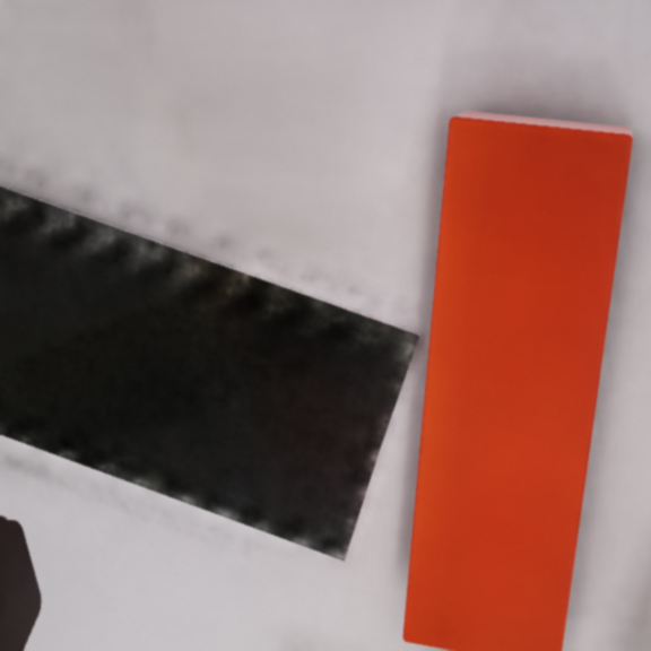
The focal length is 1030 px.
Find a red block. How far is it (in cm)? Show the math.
Position in the image: (518, 307)
Edge pixels: (426, 377), (597, 394)
Size in the image = √((597 - 426)² + (394 - 377)²) = 172 px
Actual size ≈ 2.7 cm
Depth = focal length × actual size / size in the image = 1030 × 2.7 / 172 = 16.2 cm
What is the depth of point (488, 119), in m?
0.156
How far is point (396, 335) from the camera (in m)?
0.181
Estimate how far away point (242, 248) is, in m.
0.183
